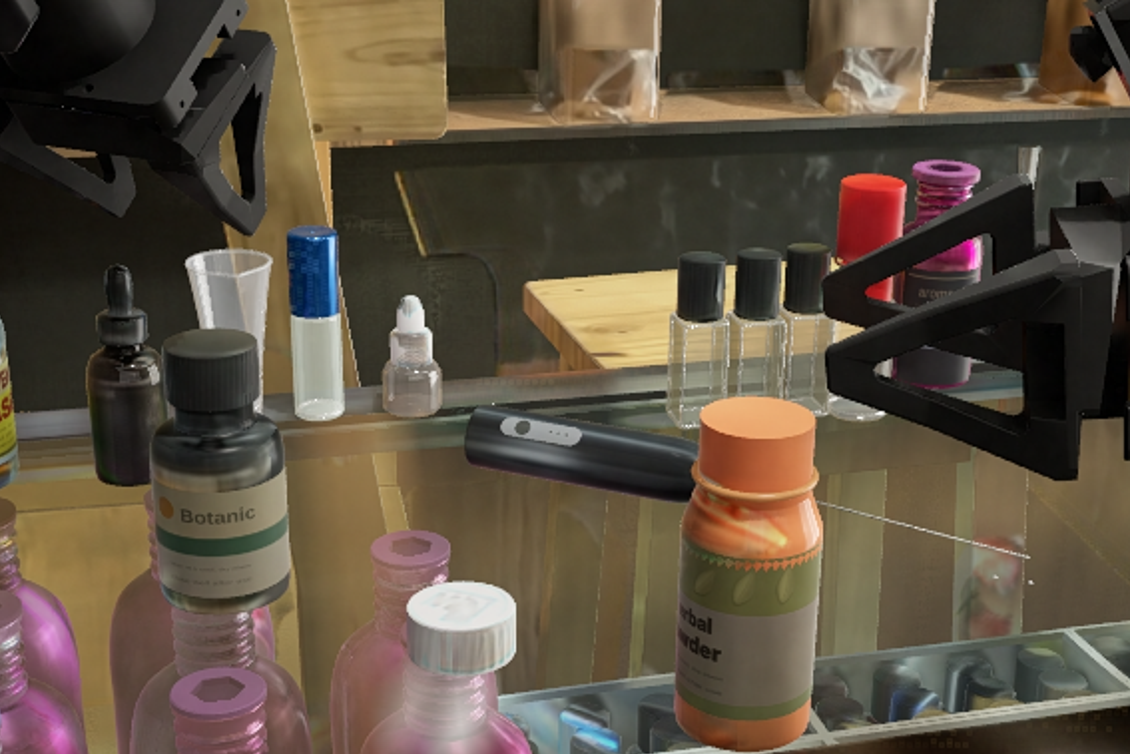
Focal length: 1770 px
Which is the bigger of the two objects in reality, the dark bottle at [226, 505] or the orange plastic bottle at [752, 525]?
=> the orange plastic bottle
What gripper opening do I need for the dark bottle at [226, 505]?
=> 0.051m
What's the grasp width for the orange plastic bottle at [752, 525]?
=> 0.047m
